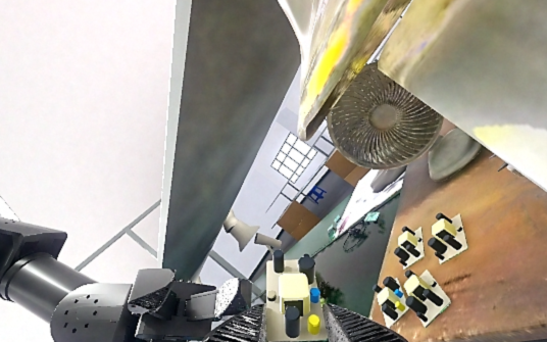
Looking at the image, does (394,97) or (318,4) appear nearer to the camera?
(318,4)

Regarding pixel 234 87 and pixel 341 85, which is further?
pixel 234 87

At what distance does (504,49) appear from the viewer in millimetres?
96

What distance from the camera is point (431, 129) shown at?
1.339 ft

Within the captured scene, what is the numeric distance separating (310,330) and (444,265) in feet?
0.650

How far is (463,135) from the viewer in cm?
37.5

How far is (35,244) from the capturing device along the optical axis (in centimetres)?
45.2

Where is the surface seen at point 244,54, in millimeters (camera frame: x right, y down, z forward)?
(-48, -189, 419)

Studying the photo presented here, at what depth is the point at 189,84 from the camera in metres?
0.342

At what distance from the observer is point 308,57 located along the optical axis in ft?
0.373

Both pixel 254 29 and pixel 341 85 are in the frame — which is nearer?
pixel 341 85

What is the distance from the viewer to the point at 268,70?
1.840ft

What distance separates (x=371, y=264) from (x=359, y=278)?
46mm

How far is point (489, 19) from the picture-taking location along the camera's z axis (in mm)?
96

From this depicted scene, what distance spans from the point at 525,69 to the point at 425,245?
28.3cm

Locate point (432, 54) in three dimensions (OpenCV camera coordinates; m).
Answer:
(0.070, -0.052, 0.116)

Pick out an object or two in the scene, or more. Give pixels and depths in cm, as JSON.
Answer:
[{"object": "circuit board", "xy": [284, 298], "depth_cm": 15.6}]

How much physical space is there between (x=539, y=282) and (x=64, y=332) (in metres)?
0.484
